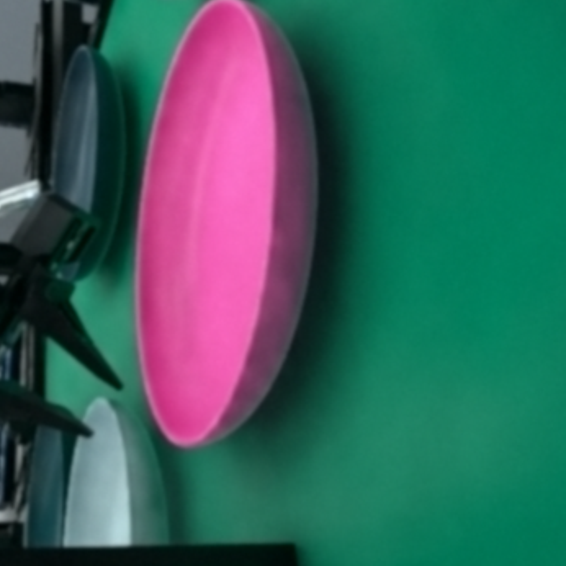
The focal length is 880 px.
(1) Tell me which of the spot at pixel <530, 54> and the magenta plate @ <249, 198> sits nearer to the lens. Use a full sentence.
Solution: Of the spot at pixel <530, 54> and the magenta plate @ <249, 198>, the shallower in depth is the spot at pixel <530, 54>.
(2) What's the camera depth reading for the wooden shelf @ <172, 558>? Use a full sentence.
Solution: Seen from the camera, the wooden shelf @ <172, 558> lies at a depth of 31.8 cm.
(3) how far away is the spot at pixel <167, 102> from the camera in this shot
Use a full sentence.
Solution: Along the camera's viewing axis, the spot at pixel <167, 102> is 45.5 cm out.
(4) The spot at pixel <296, 509> — depth? Tell me briefly.
Solution: The spot at pixel <296, 509> sits 34.4 cm from the camera.
(5) ok so the spot at pixel <151, 488> and the spot at pixel <537, 385>, which one is further away from the camera in this shot
Use a full sentence.
Solution: When the spot at pixel <151, 488> and the spot at pixel <537, 385> are compared by camera distance, the farther is the spot at pixel <151, 488>.
(6) Where along the depth axis is the spot at pixel <67, 447>, counting from the camera? Use a full sentence.
Solution: The spot at pixel <67, 447> lies at roughly 66.6 cm from the camera.
(7) From this vantage point, how far off is the spot at pixel <499, 26>? Use a full sentence.
Solution: Looking through the camera, the spot at pixel <499, 26> is about 24.1 cm away.
(8) The wooden shelf @ <172, 558> is how far from the magenta plate @ <249, 198>? Use a full sentence.
Solution: The Euclidean distance from the magenta plate @ <249, 198> to the wooden shelf @ <172, 558> measures 16.0 cm.
